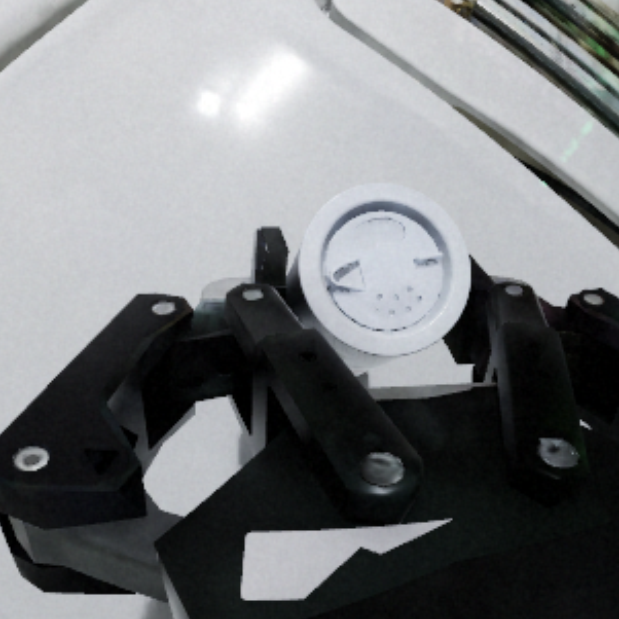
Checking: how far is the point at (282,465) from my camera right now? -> approximately 0.09 m
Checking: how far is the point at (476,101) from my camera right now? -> approximately 0.29 m
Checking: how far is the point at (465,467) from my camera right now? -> approximately 0.09 m
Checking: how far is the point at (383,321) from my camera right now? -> approximately 0.13 m
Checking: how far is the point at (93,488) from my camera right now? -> approximately 0.08 m
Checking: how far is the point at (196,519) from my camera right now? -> approximately 0.08 m
